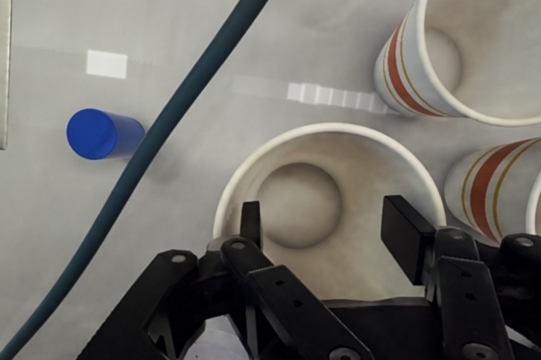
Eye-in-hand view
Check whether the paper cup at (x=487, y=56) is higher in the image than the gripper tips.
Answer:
yes
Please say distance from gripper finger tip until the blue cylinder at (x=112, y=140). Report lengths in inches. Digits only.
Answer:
5.1
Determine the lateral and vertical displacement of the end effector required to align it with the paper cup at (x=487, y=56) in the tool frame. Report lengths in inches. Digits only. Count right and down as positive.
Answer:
[+4.6, -2.5]
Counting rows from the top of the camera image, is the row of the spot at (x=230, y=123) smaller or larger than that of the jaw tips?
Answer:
smaller
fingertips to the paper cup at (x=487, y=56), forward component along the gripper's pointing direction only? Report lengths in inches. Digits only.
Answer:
4.0
